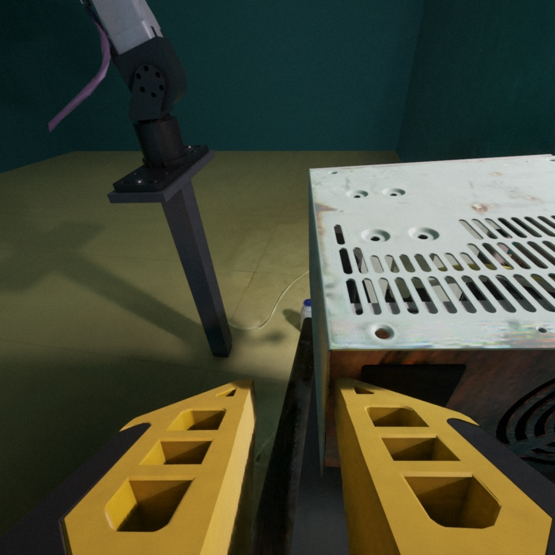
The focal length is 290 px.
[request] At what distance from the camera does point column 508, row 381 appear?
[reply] 8.6 centimetres
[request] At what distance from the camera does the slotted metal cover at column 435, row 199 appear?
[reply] 13.4 centimetres
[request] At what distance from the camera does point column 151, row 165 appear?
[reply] 42.2 centimetres
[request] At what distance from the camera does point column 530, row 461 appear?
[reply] 11.5 centimetres
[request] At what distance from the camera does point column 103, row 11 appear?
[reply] 32.2 centimetres
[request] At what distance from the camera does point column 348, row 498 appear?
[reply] 6.9 centimetres
